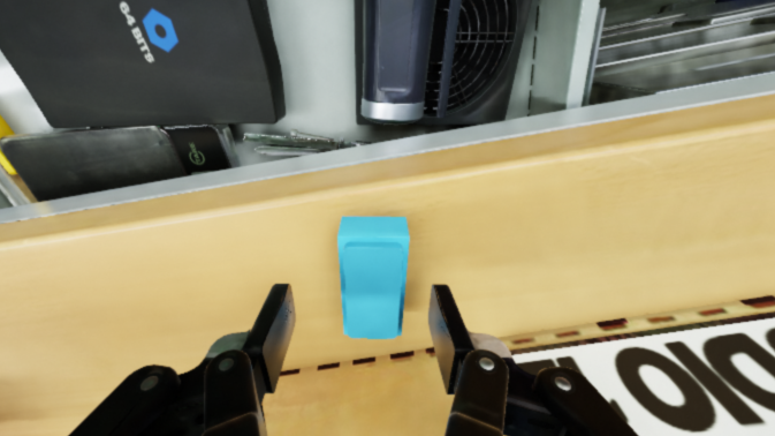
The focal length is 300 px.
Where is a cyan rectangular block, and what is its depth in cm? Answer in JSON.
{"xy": [369, 260], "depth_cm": 13.4}
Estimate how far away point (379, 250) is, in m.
0.131
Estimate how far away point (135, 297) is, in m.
0.182
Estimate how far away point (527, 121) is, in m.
0.181
